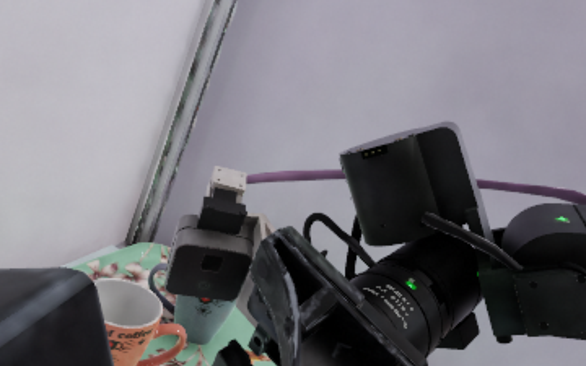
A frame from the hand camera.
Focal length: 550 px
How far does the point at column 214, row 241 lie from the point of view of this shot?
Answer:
approximately 28.9 cm
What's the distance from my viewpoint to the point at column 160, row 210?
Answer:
approximately 77.9 cm
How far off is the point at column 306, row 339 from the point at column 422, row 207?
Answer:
approximately 10.8 cm
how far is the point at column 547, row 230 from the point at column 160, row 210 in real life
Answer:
approximately 59.4 cm
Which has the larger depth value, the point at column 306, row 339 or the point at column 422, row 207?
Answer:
the point at column 422, row 207
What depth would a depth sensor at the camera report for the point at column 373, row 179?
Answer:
approximately 29.9 cm
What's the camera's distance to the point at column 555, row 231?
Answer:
approximately 26.9 cm
